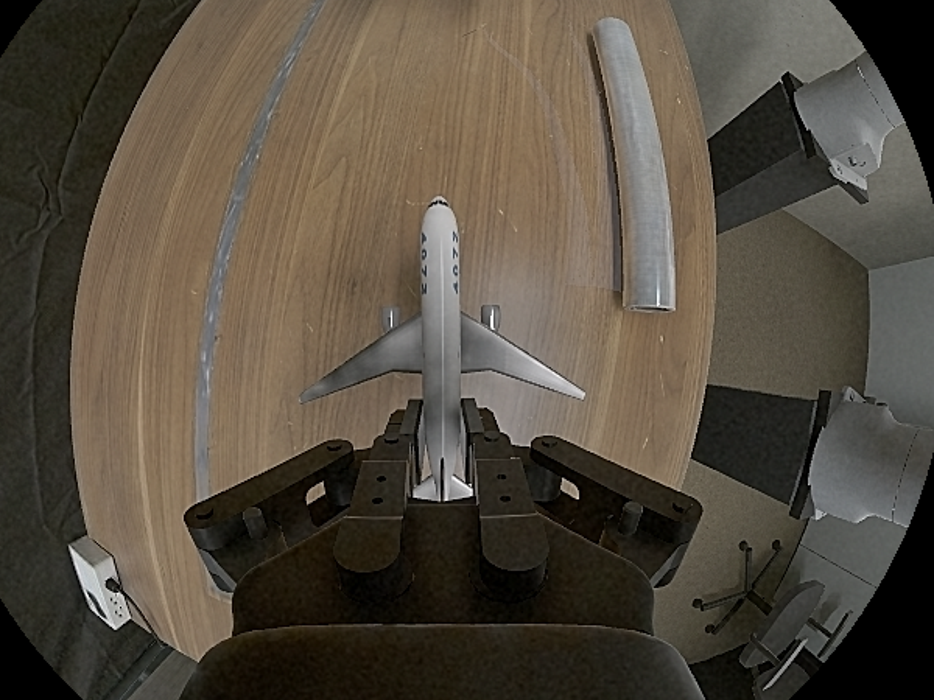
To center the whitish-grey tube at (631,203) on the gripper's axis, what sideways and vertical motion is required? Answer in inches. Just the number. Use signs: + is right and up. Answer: +5.9, +4.9
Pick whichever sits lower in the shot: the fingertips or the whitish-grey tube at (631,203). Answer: the fingertips
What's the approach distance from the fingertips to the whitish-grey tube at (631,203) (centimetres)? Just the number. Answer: 11.2
